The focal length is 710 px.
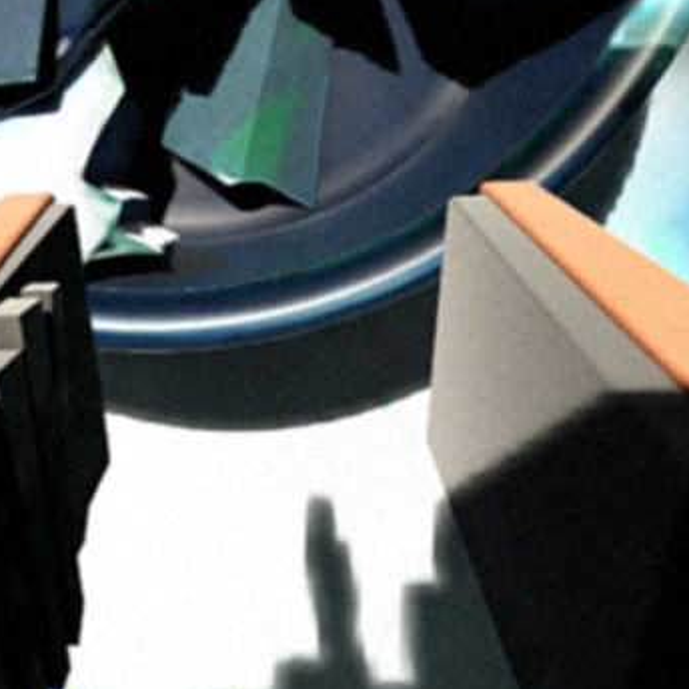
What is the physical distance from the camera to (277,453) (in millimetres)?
247

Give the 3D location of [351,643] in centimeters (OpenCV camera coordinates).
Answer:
(0.1, 10.1, 25.9)

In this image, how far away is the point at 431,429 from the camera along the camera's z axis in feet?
0.23

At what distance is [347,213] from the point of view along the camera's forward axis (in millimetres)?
201

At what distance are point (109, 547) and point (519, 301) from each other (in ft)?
0.75

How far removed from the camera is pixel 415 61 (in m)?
0.23

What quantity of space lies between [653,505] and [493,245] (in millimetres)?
23

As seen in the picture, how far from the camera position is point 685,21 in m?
0.15

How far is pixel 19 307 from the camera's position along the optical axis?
1.53 inches

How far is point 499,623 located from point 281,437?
0.20 meters

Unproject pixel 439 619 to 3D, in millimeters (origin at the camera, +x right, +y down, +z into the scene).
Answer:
(30, 93, 262)

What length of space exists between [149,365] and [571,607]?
210 mm

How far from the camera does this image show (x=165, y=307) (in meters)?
0.15

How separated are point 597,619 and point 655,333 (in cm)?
1.4

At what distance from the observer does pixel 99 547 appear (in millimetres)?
243

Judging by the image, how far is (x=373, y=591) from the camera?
0.846ft

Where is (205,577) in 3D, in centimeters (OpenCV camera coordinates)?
(-4.9, 7.9, 24.9)
